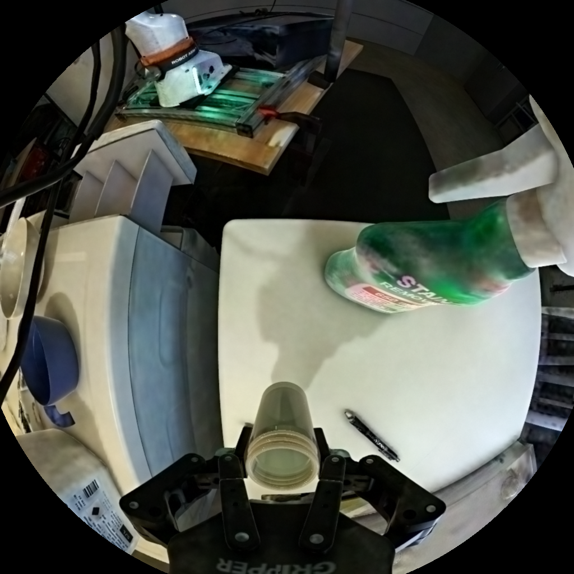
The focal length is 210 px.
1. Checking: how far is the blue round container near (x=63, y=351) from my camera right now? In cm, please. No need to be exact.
The depth is 13 centimeters.
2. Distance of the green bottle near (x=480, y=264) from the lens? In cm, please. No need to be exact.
7 centimeters from the camera.
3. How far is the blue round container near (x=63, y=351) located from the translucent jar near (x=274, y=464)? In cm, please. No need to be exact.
It's about 24 centimeters.
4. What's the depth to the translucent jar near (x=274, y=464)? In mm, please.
The camera is 120 millimeters from the translucent jar near (x=274, y=464).
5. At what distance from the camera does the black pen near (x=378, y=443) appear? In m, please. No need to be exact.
I'd say 0.22 meters.
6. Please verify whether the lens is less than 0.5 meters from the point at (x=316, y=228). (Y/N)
Y
